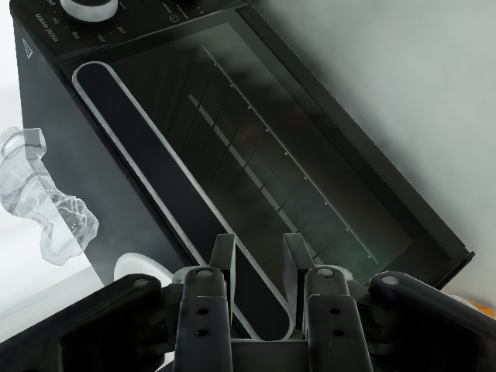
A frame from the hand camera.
Operator: How far away along the pointing direction is the crushed clear plastic bottle at (32, 203) from the gripper fingertips?
Robot: 18.3 cm.
Operator: whats the distance gripper tips -> point (172, 170)
Robot: 9.6 cm.
Operator: Needed: the hand-frame displacement taking the fingertips to point (133, 143).
Robot: Left by 7.1 cm / up by 3.5 cm / forward by 8.7 cm.
